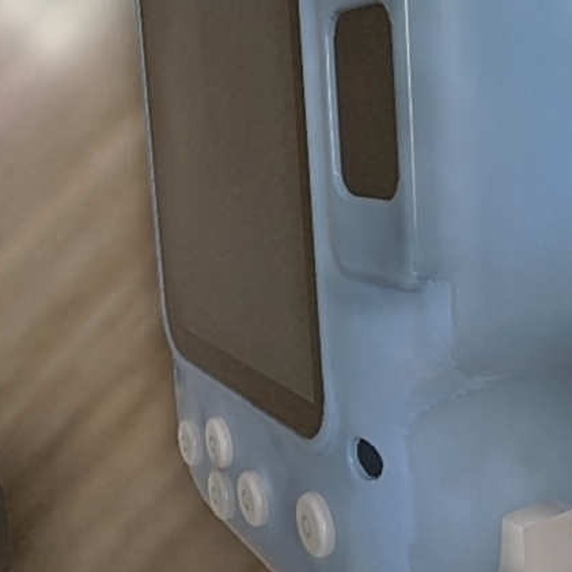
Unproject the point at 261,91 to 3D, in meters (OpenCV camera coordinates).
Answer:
(-0.002, -0.015, 0.070)

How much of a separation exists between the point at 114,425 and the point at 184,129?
0.151ft

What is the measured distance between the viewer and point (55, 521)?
4.75 inches

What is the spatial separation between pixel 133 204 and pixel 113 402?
25mm

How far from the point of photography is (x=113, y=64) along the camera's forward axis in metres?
0.109

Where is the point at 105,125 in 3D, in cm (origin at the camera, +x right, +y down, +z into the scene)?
(-2.2, -1.9, 11.1)

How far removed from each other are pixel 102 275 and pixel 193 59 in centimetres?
3.9

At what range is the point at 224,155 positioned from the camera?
0.260ft

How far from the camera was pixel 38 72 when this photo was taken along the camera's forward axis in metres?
0.109

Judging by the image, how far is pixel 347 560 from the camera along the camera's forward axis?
69 millimetres

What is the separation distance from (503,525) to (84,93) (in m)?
0.071

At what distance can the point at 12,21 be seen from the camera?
0.351 feet

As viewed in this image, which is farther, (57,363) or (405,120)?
(57,363)

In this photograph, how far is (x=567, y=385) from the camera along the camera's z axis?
0.212 feet

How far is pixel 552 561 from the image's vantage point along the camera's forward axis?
6.5 cm

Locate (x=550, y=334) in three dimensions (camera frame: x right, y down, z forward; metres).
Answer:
(0.017, 0.003, 0.058)

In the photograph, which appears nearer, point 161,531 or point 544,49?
point 544,49

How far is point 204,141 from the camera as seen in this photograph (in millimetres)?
83

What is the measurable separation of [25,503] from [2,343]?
21mm

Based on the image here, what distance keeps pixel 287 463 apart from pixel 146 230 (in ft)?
0.150
